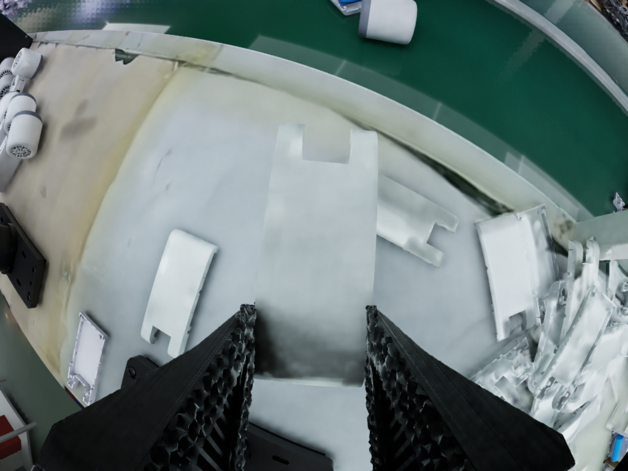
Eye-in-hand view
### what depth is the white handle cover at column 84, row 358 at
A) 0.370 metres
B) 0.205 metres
B)

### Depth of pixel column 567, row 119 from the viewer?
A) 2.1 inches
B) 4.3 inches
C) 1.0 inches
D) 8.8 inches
D)

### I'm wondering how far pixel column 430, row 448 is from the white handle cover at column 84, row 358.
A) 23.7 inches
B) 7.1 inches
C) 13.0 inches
C)

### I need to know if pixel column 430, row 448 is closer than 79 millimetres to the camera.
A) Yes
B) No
A)

